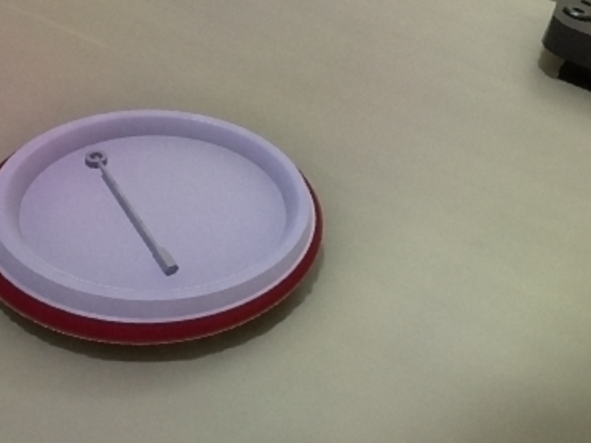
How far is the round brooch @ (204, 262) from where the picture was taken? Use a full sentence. From where the picture was taken, the round brooch @ (204, 262) is about 9.6 centimeters away.
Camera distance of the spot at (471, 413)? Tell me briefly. The scene depth at the spot at (471, 413) is 8.8 centimeters.
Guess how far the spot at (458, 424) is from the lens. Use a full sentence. Measured from the camera, the spot at (458, 424) is 8.7 centimeters away.
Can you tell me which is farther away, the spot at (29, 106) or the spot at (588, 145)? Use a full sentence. Comparing the spot at (29, 106) with the spot at (588, 145), the object at greater depth is the spot at (588, 145).
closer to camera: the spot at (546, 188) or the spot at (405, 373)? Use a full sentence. Between the spot at (546, 188) and the spot at (405, 373), the lens is nearest to the spot at (405, 373).
